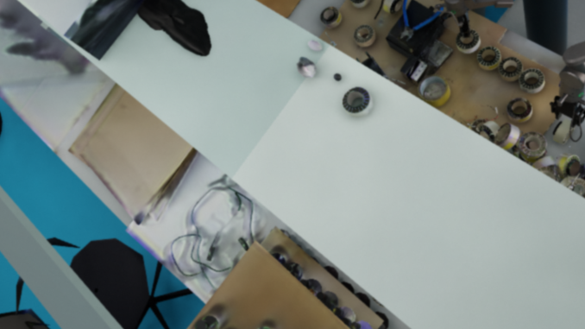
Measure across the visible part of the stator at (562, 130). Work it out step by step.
Actual size ~ 6.6 cm
Opposite edges: (557, 142), (568, 120)
Size in the image = sqrt((568 - 557)**2 + (142 - 120)**2) = 25 px
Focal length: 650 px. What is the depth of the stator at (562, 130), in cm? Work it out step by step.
Depth = focal length * actual size / size in the image = 650 * 6.6 / 25 = 171.6 cm
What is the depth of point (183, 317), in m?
2.94
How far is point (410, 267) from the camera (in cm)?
139.4
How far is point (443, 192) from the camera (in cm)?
141.7
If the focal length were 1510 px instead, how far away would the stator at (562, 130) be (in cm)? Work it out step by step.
Depth = focal length * actual size / size in the image = 1510 * 6.6 / 25 = 398.6 cm
